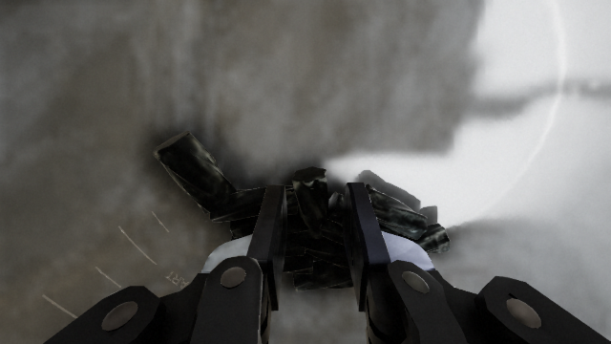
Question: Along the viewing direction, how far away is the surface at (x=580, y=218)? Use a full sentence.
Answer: The camera sees the surface at (x=580, y=218) at a depth of 104 mm.

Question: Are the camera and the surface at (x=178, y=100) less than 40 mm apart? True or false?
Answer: False.

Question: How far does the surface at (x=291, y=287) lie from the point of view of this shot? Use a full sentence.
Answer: In camera coordinates, the surface at (x=291, y=287) has a depth of 148 mm.

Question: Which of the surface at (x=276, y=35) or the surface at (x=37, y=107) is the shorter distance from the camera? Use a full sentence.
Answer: For the surface at (x=276, y=35) versus the surface at (x=37, y=107), closer to the camera is the surface at (x=37, y=107).

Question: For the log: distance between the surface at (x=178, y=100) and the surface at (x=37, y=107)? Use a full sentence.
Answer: The actual distance between the surface at (x=178, y=100) and the surface at (x=37, y=107) is close to 43 mm.

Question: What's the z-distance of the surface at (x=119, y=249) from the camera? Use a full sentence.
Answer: As far as I can tell, the surface at (x=119, y=249) is 92 mm from the camera.

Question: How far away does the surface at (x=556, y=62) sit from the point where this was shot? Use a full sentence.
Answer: The z-distance from the camera to the surface at (x=556, y=62) is 91 mm.

